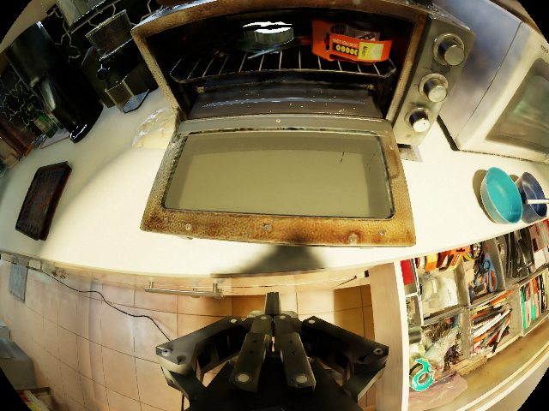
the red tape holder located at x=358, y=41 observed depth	7.8 inches
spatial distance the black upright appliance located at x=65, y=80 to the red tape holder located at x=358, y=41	29.6 inches
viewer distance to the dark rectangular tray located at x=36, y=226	15.0 inches
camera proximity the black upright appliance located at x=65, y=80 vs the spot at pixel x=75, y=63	the black upright appliance located at x=65, y=80
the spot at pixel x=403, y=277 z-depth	15.5 inches
